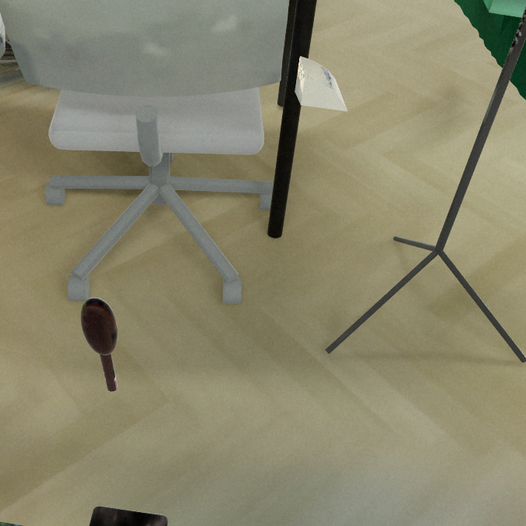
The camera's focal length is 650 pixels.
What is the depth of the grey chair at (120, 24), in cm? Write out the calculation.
True size ≈ 44.0 cm
Endpoints: (1, 17), (285, 35)
Size in pixels = √((285 − 1)² + (35 − 17)²) = 285 px
Depth = focal length × true size / size in pixels = 650 × 44.0 / 285 = 100.4 cm
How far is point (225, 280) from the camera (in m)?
1.463
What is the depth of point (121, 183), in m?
1.602
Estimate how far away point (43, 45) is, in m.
1.035
